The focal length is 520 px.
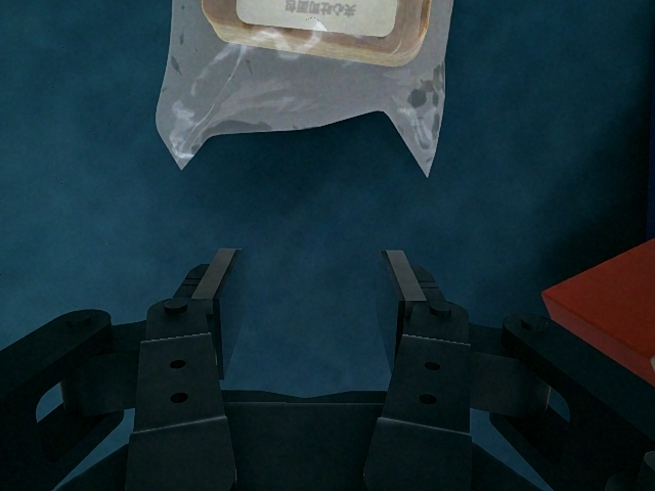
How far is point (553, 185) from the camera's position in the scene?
0.689 feet

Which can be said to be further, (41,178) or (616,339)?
(41,178)

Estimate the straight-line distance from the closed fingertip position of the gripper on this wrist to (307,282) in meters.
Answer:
0.061

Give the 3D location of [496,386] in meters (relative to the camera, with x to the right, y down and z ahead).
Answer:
(0.036, 0.030, 0.108)

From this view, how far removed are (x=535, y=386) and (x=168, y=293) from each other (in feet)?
0.503

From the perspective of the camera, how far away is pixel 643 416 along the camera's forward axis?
8.1 centimetres

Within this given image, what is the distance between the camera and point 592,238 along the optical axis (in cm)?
21.4

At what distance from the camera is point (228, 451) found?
61 mm

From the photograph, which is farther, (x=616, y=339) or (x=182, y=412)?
(x=616, y=339)

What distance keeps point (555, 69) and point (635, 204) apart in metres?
0.065

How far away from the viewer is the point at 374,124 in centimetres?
20.4

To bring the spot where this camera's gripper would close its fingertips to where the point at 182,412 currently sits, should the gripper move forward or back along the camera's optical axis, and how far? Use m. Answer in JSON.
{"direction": "back", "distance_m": 0.081}

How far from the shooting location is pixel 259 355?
0.720ft

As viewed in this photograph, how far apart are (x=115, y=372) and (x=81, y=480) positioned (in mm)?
40

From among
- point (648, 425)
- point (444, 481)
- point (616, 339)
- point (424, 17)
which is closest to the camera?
point (444, 481)

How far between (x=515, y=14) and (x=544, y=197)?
7.2 cm

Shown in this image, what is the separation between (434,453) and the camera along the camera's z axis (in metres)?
0.062

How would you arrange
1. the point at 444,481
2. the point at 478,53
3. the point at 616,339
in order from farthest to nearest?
1. the point at 478,53
2. the point at 616,339
3. the point at 444,481

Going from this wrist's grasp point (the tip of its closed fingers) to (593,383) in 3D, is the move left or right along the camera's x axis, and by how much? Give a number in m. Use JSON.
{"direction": "right", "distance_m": 0.051}

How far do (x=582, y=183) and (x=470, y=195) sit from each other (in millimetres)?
46

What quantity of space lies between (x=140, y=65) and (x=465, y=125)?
128 mm

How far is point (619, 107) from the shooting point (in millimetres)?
205

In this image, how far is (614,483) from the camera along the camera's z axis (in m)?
0.078

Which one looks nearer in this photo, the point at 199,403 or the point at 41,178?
the point at 199,403

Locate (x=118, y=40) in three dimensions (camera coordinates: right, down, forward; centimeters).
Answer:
(-7.9, -7.8, 19.6)

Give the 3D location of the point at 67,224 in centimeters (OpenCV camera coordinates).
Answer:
(-10.5, -0.8, 20.7)

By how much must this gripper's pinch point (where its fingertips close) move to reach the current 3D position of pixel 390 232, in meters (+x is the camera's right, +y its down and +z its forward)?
(0.031, -0.017, 0.058)
